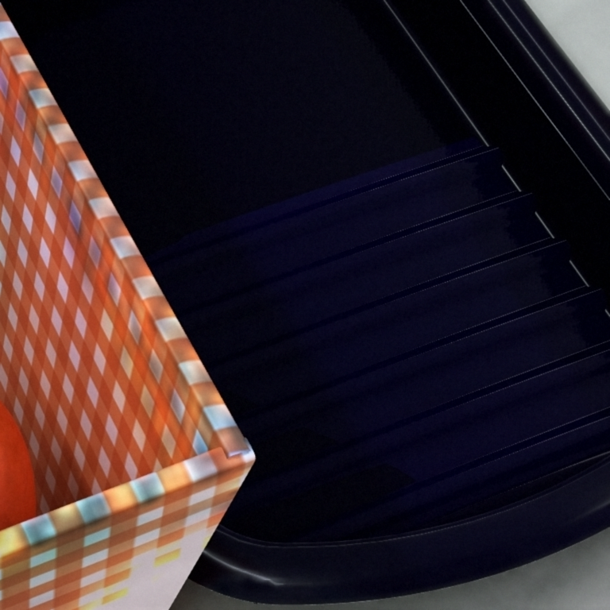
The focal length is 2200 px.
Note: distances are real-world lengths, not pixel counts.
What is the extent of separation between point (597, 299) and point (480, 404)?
0.145ft

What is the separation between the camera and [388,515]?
1.607 ft

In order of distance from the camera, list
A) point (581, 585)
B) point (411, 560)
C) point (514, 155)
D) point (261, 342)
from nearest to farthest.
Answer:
point (411, 560) → point (581, 585) → point (261, 342) → point (514, 155)

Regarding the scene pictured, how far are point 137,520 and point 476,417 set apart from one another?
5.59 inches

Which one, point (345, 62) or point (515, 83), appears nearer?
point (515, 83)

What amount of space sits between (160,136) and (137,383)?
0.159 metres

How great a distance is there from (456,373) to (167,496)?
0.490ft

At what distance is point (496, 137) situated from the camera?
561mm

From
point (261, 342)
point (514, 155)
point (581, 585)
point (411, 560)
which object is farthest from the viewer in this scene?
point (514, 155)

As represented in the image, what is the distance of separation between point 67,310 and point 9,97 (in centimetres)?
4.6

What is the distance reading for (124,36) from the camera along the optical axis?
1.914ft

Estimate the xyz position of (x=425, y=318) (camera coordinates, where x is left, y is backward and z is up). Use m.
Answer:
(-0.029, -0.526, -0.003)

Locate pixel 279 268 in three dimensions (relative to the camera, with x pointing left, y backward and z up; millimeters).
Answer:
(6, -535, 9)

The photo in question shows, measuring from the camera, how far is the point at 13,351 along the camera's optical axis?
1.563 ft

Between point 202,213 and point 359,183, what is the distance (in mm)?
41

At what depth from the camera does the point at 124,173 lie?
554mm

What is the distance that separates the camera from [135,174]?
55.3 centimetres

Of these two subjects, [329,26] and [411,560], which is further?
[329,26]

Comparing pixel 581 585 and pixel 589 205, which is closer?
pixel 581 585

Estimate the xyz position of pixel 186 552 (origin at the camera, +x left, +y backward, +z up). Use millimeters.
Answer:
(22, -410, -46)

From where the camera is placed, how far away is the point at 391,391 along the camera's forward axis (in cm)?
51.3

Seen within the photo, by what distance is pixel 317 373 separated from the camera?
1.691 ft

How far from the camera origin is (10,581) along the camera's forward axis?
1.254 ft
